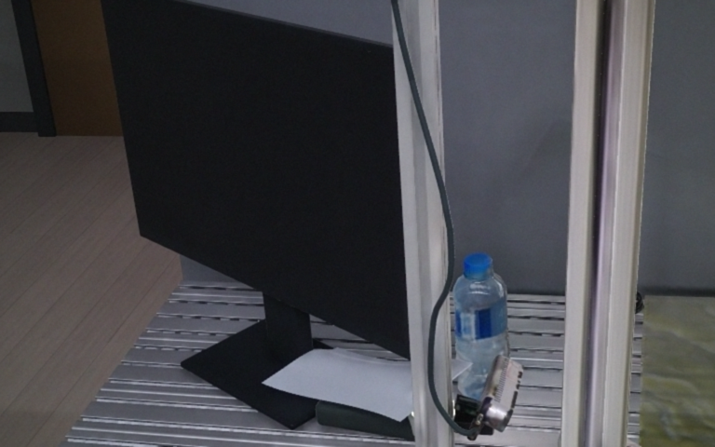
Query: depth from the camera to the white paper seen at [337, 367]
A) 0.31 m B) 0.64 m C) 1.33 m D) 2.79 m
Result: C)
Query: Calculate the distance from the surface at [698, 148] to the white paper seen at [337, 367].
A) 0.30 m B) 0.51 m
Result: B)
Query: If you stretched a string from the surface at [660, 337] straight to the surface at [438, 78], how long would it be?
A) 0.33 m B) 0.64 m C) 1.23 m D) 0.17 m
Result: B)
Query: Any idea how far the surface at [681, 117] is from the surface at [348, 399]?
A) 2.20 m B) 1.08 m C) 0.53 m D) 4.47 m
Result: C)
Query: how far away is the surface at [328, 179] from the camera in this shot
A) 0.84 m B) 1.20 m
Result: B)
